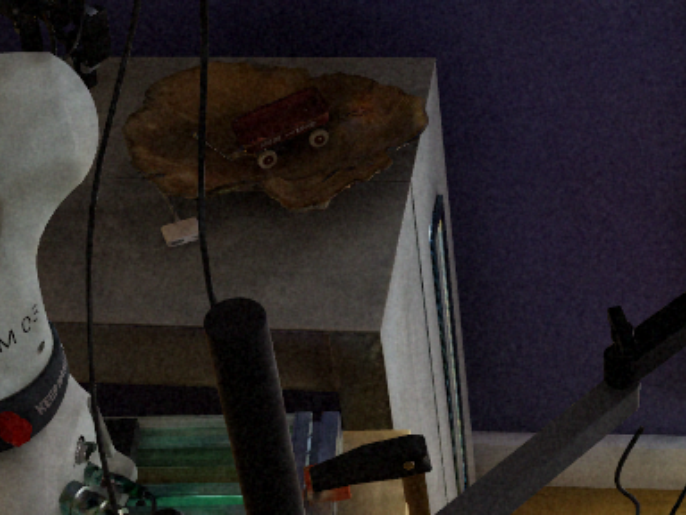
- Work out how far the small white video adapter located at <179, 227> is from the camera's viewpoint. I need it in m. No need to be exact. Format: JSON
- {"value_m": 1.7}
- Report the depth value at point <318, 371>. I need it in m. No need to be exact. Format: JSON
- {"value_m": 1.7}
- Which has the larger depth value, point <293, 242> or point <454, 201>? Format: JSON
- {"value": "point <454, 201>"}
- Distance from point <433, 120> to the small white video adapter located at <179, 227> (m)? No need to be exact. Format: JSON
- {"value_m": 0.3}
